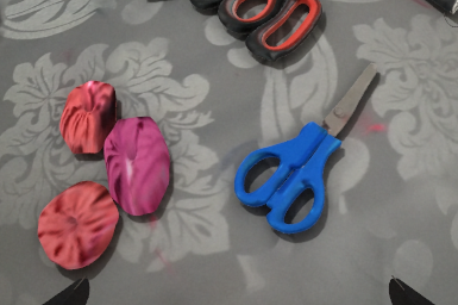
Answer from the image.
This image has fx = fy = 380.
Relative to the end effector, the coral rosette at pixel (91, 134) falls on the left.
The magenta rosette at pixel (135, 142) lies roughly 11.9 centimetres from the fingertips.
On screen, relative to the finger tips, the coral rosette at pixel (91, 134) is higher.
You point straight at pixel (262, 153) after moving 1.4 centimetres to the right and 0.7 centimetres up.
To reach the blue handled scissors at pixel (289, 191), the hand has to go right.
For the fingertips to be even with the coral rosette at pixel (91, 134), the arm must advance 10.5 centimetres.
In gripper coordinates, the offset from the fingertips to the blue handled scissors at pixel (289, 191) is 2.9 centimetres to the right, 1.0 centimetres down and 8.5 centimetres forward.
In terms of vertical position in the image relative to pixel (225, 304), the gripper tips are further up.
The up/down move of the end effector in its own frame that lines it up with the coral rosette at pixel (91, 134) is 1.6 centimetres up.
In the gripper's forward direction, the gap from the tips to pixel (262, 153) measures 10.0 centimetres.
